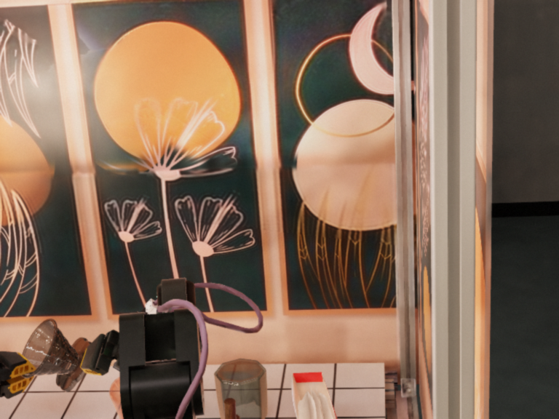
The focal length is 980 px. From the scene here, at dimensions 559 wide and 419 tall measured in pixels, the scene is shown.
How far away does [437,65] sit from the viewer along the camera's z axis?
2.159 ft

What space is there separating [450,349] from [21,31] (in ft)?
4.126

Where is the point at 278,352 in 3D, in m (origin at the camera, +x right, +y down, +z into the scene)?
(-0.002, 0.285, 1.948)

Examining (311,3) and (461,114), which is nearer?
(461,114)

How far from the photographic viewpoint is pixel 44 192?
1866 mm

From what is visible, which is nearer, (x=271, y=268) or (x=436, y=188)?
(x=436, y=188)

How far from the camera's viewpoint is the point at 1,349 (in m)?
1.993

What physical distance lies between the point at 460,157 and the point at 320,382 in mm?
1016

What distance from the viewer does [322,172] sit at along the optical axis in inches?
71.33

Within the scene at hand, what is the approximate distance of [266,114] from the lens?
1782mm

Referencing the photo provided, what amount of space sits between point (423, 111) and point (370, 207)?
13.94 inches

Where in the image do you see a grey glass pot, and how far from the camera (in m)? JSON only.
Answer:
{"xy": [251, 382], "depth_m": 1.700}

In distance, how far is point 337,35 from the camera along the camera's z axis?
172.3 cm

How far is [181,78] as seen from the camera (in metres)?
1.771

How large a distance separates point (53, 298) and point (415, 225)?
0.728 meters

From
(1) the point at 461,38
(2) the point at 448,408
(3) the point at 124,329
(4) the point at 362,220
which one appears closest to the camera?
(1) the point at 461,38

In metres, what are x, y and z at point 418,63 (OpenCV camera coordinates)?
(0.225, -0.236, 1.579)

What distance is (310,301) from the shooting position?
1.904 meters

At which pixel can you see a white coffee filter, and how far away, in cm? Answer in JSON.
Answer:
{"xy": [308, 409], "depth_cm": 163.8}
